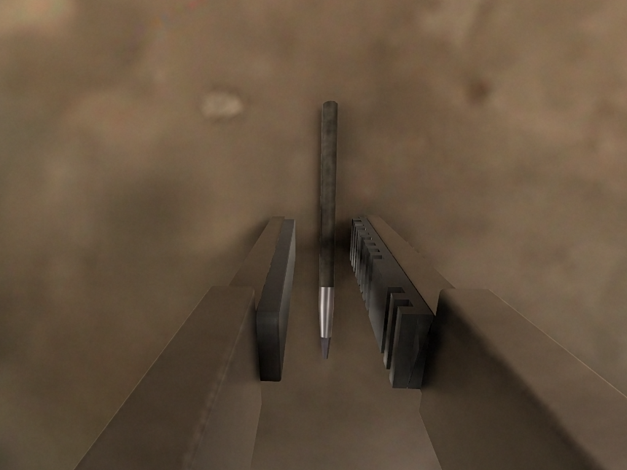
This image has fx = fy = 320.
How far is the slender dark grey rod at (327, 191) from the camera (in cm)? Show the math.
Real size: about 7.4 cm
Edge pixels: (324, 359), (330, 100)
Apparent size = sqrt((330 - 324)^2 + (359 - 100)^2) = 259 px
Distance from the camera = focal length * real size / apparent size = 320 * 7.4 / 259 = 9.1 cm
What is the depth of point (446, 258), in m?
0.09
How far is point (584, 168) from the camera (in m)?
0.09
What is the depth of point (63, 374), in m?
0.11
